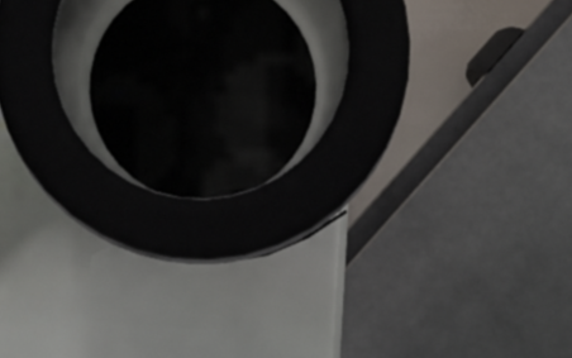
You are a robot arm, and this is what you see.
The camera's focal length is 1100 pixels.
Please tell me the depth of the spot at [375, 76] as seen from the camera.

Estimated at 74 millimeters.

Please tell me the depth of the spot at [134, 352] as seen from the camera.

Estimated at 188 millimeters.

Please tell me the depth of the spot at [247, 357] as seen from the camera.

Estimated at 189 millimeters.

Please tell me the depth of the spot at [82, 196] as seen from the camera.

Estimated at 73 millimeters.

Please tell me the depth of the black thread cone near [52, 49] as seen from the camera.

Estimated at 73 millimeters.

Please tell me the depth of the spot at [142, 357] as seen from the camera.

Estimated at 188 millimeters.

